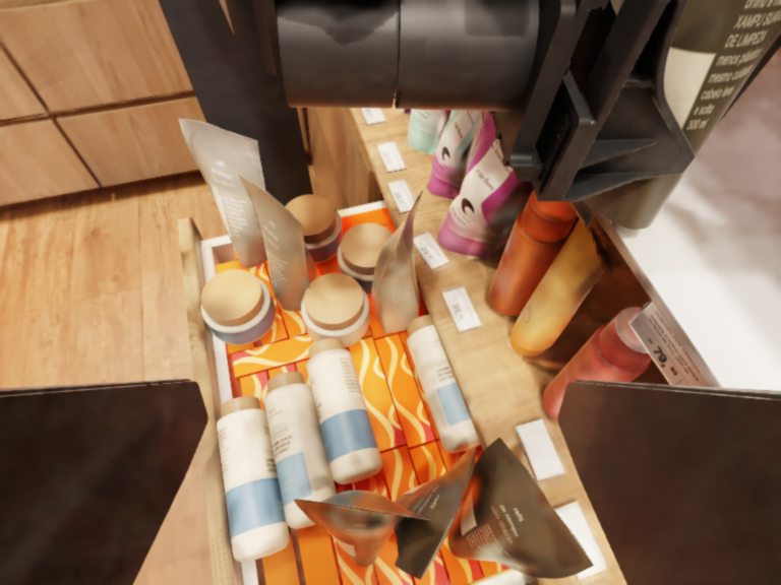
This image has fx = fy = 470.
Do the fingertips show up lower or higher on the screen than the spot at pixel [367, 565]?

higher

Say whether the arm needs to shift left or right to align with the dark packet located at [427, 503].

right

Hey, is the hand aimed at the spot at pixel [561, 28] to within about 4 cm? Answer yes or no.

no

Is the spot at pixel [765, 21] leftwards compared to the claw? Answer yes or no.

no

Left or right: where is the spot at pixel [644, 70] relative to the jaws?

right

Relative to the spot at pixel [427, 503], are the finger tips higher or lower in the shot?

higher

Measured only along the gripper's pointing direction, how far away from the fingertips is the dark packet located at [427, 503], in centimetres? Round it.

16 cm

